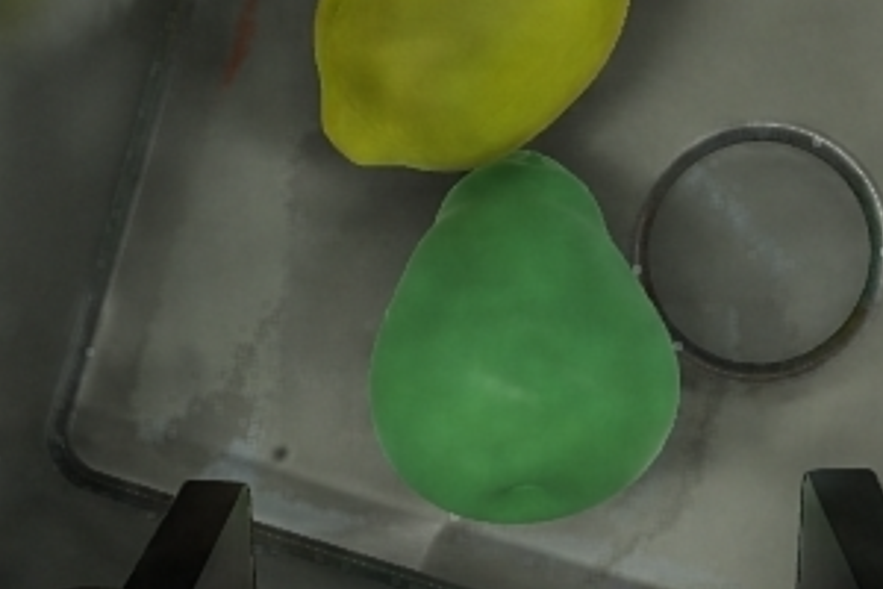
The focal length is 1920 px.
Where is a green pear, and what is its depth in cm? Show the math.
Pixel: (501, 293)
Opposite edges: (432, 224), (591, 509)
Size in pixels = √((591 − 432)² + (509 − 224)²) = 326 px
True size ≈ 5.0 cm
Distance from the camera = focal length × true size ÷ size in pixels = 1920 × 5.0 ÷ 326 = 29.4 cm
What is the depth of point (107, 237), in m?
0.316
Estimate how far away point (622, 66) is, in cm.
31.4
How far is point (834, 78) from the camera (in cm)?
31.4
